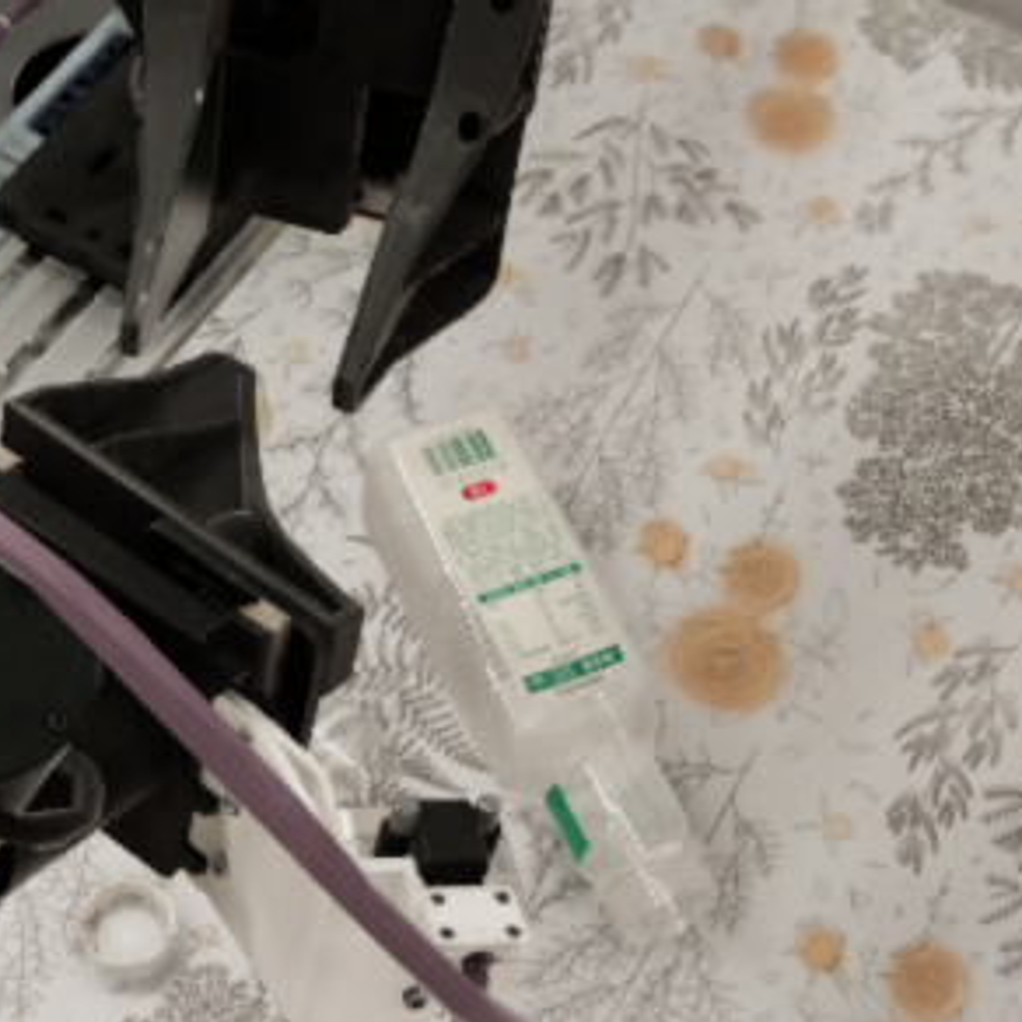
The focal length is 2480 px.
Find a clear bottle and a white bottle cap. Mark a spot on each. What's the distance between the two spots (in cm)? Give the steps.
Clear bottle: pixel (547, 628), depth ≈ 86.1 cm
White bottle cap: pixel (127, 929), depth ≈ 85.4 cm
Offset across the image ≈ 17.9 cm
Depth offset = 86.1 - 85.4 = 0.7 cm
Total distance = √(offset across the image² + depth offset²) = √(17.9² + 0.7²) = 17.9 cm
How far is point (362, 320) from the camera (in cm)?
64.4
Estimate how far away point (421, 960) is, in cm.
40.2
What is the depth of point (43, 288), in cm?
101.6
